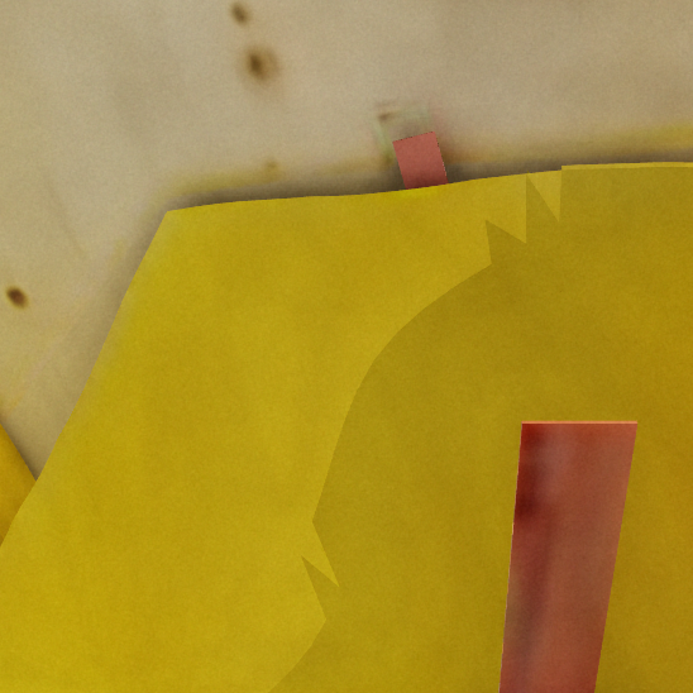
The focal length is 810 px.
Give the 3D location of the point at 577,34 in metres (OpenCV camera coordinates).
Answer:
(0.048, -0.065, 0.165)

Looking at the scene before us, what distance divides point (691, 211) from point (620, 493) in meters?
0.105

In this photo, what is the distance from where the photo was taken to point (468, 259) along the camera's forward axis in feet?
0.559

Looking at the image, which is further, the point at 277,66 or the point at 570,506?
the point at 277,66

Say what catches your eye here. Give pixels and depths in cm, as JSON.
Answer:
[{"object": "reddish strip", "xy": [565, 646], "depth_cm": 8.0}]

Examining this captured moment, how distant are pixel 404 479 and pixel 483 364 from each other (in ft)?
0.096

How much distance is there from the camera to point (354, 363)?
0.176 meters

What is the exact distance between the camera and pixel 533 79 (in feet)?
0.564

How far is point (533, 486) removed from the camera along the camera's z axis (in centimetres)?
7.1

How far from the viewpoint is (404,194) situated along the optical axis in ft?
0.581

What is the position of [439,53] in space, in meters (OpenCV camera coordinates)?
(0.020, -0.064, 0.174)

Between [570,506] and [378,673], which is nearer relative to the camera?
[570,506]

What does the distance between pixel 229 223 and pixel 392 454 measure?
0.218ft

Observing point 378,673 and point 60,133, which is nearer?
point 378,673

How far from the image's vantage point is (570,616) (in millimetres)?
78

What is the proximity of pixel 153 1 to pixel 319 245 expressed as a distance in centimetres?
6.8

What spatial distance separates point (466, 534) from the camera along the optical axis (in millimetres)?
161

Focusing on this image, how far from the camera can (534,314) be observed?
0.534ft
